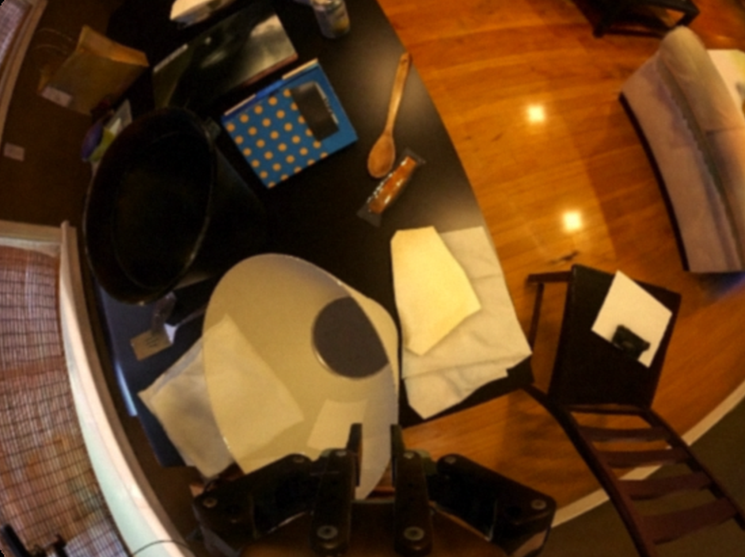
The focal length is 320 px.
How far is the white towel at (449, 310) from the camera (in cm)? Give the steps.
Real span ≈ 19.5 cm
Edges: (401, 328), (507, 289)
Span in pixels = sqrt((507 - 401)^2 + (328 - 289)^2) = 113 px
Distance = focal length * real span / span in pixels = 320 * 19.5 / 113 = 55.2 cm
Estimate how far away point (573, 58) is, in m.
1.257
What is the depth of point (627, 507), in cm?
38.6
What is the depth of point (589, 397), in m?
0.812
